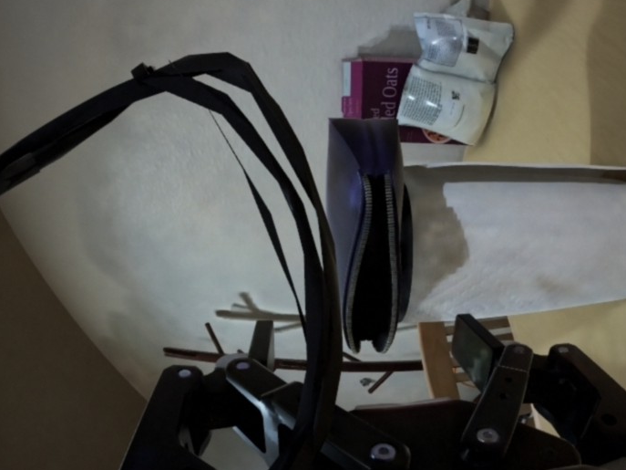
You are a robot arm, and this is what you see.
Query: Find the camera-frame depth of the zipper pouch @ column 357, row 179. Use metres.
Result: Around 0.203 metres.
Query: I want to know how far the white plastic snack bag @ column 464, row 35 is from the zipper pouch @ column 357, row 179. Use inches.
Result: Around 20.2 inches.
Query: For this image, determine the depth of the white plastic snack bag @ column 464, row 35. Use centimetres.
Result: Around 51.5 centimetres.
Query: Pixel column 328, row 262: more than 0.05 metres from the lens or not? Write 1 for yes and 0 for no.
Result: 1
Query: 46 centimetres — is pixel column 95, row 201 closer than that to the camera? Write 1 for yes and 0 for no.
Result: 0
